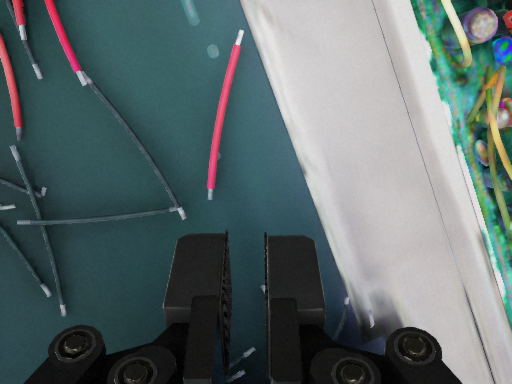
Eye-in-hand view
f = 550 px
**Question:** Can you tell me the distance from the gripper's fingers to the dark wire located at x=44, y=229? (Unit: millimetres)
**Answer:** 85 mm

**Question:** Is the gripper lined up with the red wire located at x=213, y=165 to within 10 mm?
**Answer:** no

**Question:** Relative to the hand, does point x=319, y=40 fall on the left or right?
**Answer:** right

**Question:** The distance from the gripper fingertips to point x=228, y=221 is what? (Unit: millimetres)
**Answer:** 65 mm

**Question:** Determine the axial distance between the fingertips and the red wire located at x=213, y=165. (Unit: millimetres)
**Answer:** 58 mm

